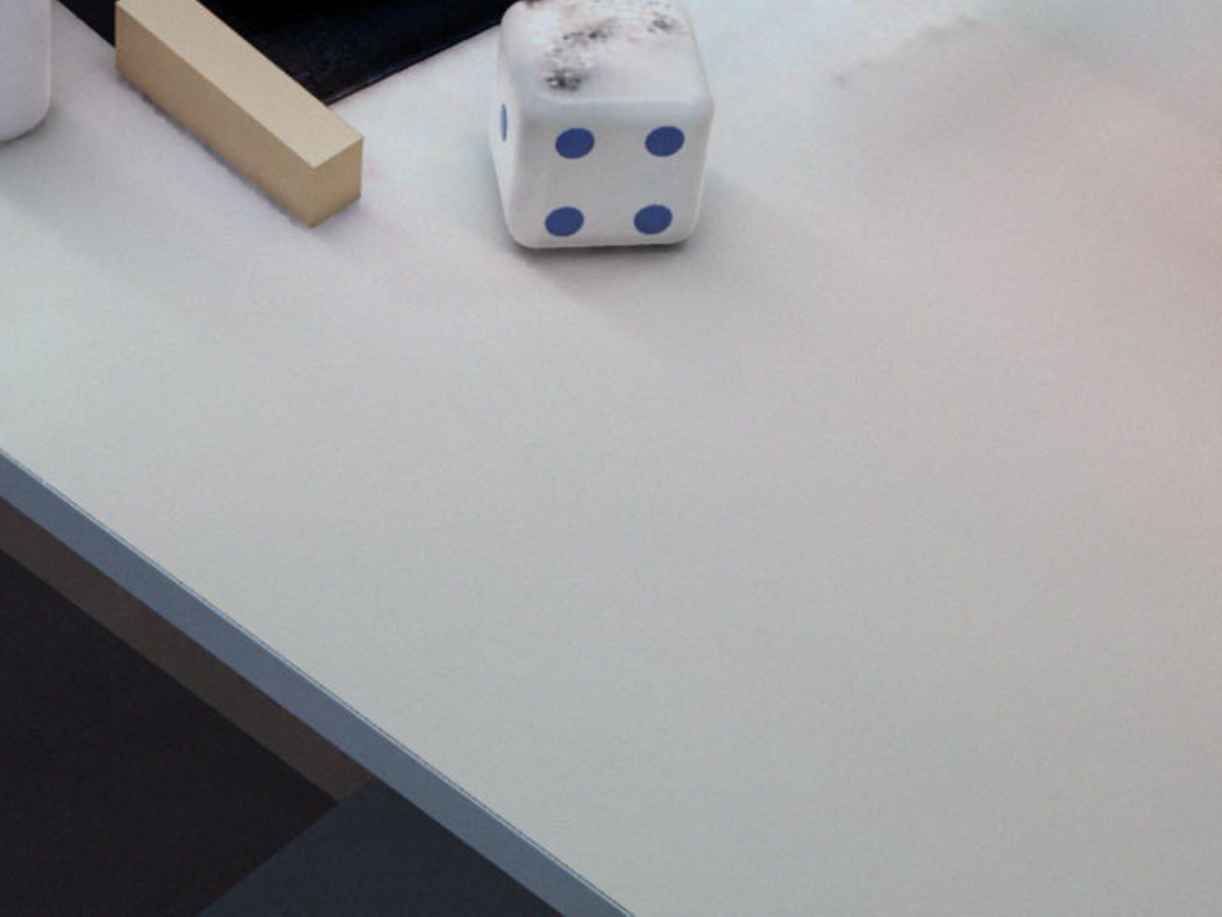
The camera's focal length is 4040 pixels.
Prompt: How far away does the tan rectangular block sit from the point where this was shot?
Response: 174 centimetres

Prompt: How wide is the tan rectangular block, for grasping purposes?
Response: 5 centimetres

Prompt: Compute the real length of the tan rectangular block.
Response: 14 centimetres

